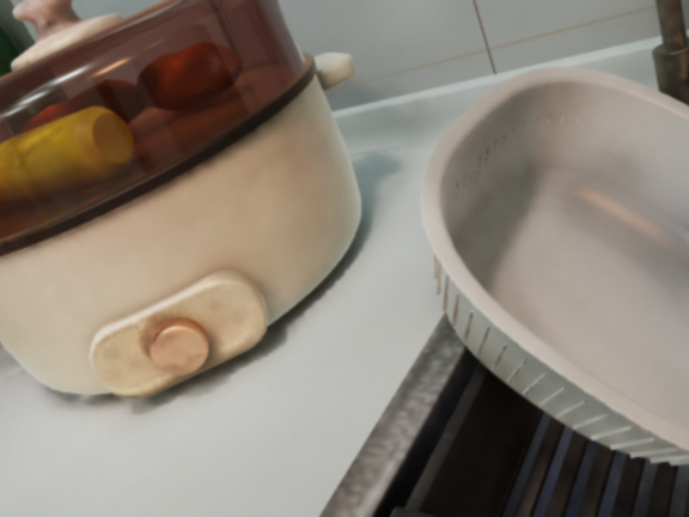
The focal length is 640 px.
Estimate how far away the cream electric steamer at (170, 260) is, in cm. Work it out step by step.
True span ≈ 13.7 cm
Edge pixels: (131, 182), (222, 362)
Span in the image = sqrt((222 - 131)^2 + (362 - 182)^2) = 202 px
Depth = focal length * true span / span in the image = 640 * 13.7 / 202 = 43.4 cm
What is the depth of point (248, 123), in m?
0.43
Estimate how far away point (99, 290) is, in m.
0.42
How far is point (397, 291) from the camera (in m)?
0.46
